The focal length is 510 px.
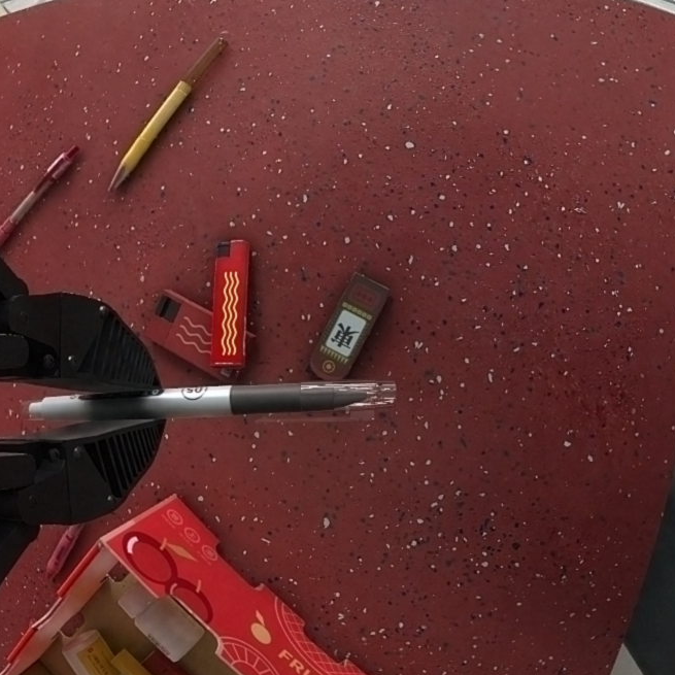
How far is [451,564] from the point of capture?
298 mm

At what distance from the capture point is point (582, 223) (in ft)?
0.948

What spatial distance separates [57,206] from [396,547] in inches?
13.79

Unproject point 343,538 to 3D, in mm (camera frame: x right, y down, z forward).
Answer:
(3, 128, 310)

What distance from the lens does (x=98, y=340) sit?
0.136 metres

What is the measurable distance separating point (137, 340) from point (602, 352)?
0.261 m

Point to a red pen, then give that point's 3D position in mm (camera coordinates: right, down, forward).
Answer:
(61, 162), at (-208, -137, 335)

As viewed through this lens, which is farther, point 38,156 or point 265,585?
point 38,156

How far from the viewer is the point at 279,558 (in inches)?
12.42

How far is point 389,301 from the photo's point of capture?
1.011 feet

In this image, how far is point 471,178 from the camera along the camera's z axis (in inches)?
11.87

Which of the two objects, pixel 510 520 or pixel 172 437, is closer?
pixel 510 520

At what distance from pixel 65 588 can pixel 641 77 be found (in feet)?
1.601

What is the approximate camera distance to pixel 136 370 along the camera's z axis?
159 mm

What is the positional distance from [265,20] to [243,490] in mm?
331

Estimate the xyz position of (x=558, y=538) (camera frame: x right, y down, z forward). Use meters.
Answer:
(0.141, 0.126, 0.288)

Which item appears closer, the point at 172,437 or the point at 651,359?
the point at 651,359

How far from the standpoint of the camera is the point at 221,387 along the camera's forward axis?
16.8 centimetres
